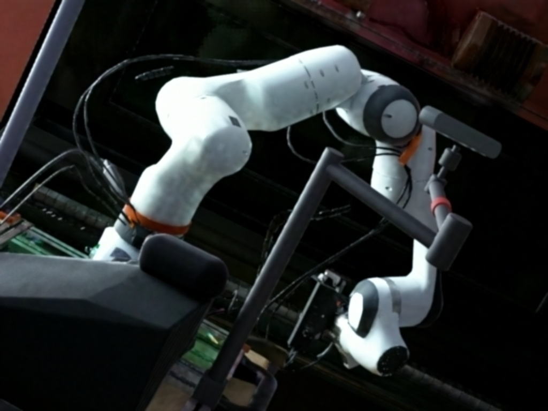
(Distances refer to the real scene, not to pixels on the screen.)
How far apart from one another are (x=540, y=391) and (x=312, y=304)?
23.41 inches

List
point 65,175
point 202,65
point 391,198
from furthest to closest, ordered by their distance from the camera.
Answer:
point 202,65 > point 65,175 > point 391,198

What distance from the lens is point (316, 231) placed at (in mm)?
2888

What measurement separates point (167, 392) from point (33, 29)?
4.694 ft

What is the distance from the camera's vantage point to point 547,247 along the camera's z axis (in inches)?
113.41

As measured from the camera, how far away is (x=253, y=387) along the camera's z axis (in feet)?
7.182

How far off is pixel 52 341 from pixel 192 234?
2.800 feet

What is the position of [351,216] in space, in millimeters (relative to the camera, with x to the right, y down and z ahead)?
(182, 26, 2869)

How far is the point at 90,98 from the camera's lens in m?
2.789

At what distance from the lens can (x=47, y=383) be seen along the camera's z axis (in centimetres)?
170.4

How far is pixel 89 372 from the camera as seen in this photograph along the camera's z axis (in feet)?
5.618

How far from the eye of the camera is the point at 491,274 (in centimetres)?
290.4

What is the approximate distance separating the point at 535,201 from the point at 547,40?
506mm

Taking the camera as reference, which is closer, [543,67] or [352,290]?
[352,290]

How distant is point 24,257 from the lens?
76.33 inches

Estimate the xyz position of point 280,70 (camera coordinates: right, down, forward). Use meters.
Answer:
(0.011, -0.230, 2.099)

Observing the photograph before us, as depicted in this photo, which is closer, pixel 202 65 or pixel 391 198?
pixel 391 198
